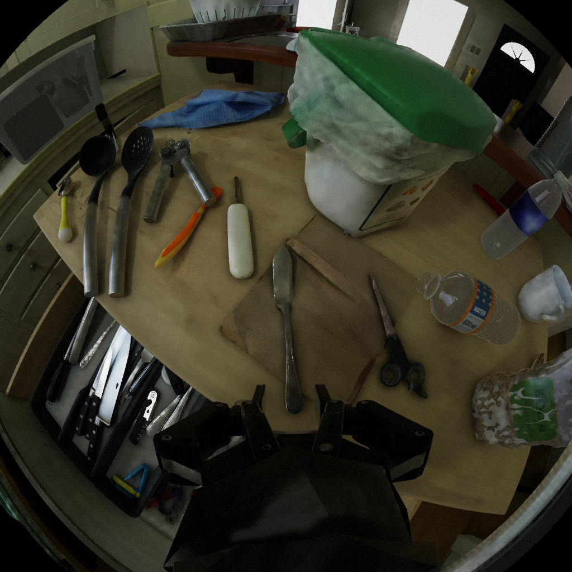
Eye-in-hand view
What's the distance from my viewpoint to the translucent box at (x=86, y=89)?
0.424 m.
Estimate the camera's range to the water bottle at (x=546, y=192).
0.201 m.
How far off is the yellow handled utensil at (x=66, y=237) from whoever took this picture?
0.282 m.
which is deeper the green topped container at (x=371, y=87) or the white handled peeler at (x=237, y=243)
The white handled peeler.
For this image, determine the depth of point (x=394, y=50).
0.150 m.
